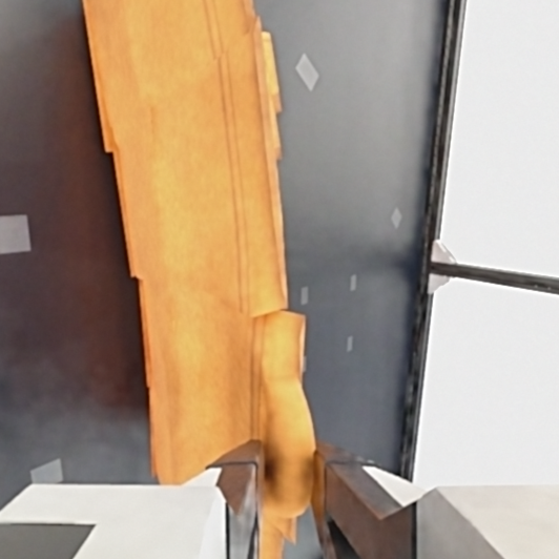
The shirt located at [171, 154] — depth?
~16.2 cm
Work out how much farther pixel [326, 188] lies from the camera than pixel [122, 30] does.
~24.4 cm
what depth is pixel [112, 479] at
~29.7 cm
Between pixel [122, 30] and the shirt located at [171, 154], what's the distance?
~6.7 cm
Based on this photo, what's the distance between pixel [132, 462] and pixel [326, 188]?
~31.6 cm
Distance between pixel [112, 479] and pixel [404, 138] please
~48.8 cm
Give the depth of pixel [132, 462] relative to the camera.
~30.7 cm
